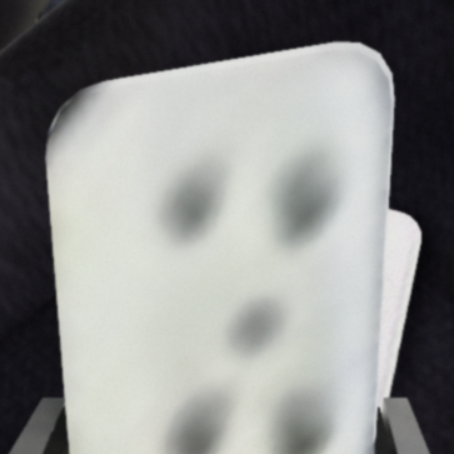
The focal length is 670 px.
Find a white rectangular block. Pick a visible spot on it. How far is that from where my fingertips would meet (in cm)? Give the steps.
Where the fingertips would meet: pixel (225, 432), depth ≈ 11.7 cm
White rectangular block: pixel (179, 393), depth ≈ 10.3 cm
Ahead = object depth - fingertip depth = 10.3 - 11.7 = -1.4 cm
Right of the fingertips ≈ -0.6 cm
Down from the fingertips ≈ -0.8 cm
Distance = √(ahead² + right² + down²) = √((-1.4)² + (-0.6)² + (-0.8)²) = 1.7 cm
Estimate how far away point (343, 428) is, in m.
0.105
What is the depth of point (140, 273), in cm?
9.9
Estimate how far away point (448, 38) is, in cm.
19.6
